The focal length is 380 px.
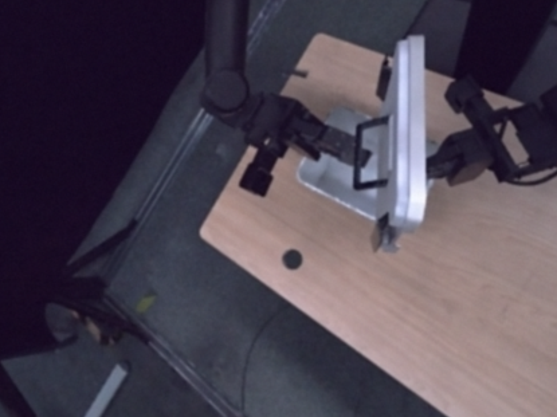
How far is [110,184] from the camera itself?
72.79 inches

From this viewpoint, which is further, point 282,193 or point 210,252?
point 210,252

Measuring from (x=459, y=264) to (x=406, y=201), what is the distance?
46.6 cm

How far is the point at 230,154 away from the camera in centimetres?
171.4

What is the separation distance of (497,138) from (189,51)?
1.575m

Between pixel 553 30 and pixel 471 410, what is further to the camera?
pixel 553 30

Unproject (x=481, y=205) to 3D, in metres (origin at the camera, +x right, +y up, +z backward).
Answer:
(0.394, 0.006, -0.809)

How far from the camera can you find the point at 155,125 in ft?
6.148

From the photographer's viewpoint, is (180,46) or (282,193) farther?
(180,46)

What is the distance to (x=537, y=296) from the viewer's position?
762 millimetres

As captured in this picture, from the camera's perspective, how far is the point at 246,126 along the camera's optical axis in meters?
0.691

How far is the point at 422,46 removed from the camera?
18.41 inches

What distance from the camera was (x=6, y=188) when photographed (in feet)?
4.763

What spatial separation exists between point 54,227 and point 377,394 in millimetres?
1558

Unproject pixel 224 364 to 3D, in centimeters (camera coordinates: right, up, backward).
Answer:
(-22.6, -64.0, -157.6)

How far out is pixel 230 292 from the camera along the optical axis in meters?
1.615

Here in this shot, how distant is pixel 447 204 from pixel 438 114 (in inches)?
7.65
